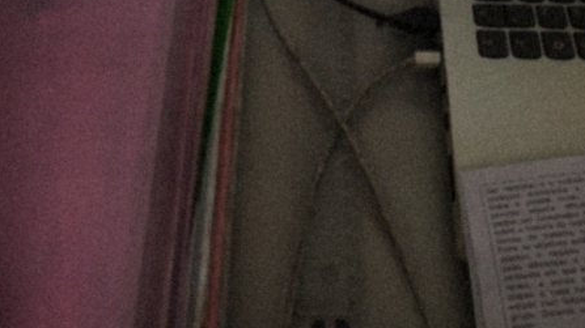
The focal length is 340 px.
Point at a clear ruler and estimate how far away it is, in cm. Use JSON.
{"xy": [339, 269], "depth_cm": 17.2}
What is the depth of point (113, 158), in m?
0.126
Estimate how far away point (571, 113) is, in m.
0.187
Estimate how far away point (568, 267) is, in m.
0.155
